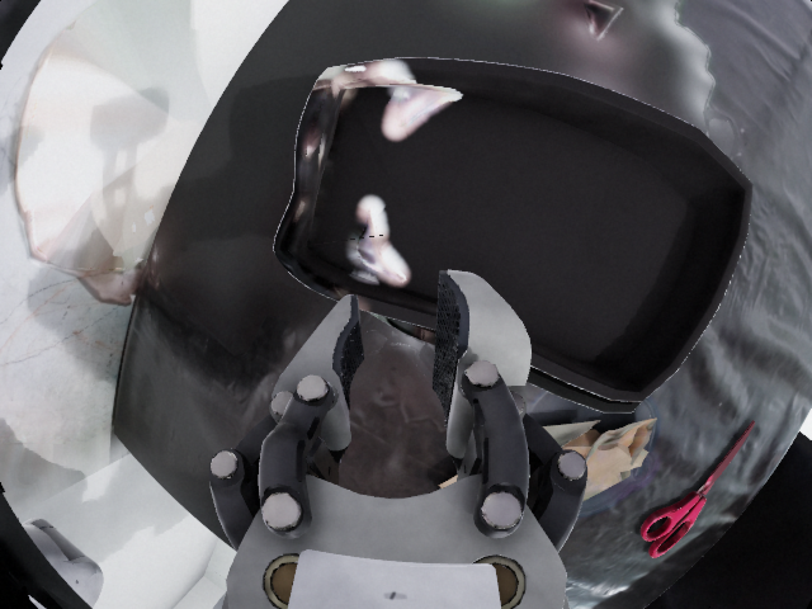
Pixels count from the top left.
Q: From this vantage point, how far off is the black container @ <457, 180>? No need to be exact. Reply in plain English.
A: Roughly 0.19 meters.
Q: How far from the tips of my gripper is the surface at <397, 184>? No need to be exact. Reply in plain English.
A: The fingertips are 0.09 meters from the surface at <397, 184>.
Q: Distance the end effector must still advance to draw even with the surface at <374, 234>? No need to be exact. Reply in plain English.
A: 0.09 meters from the fingertips.
Q: Does reaching the black container @ <457, 180> mean moving the hand left or right? Reply in plain English.
A: Right for the black container @ <457, 180>.
Q: Looking at this frame, how far are the fingertips from the surface at <504, 141>? No need to be exact. Reply in plain English.
A: About 0.11 meters.
Q: Lateral offset direction of the surface at <374, 234> relative to the TCP: left or right? Reply in plain English.
A: Left, as far as I can tell.
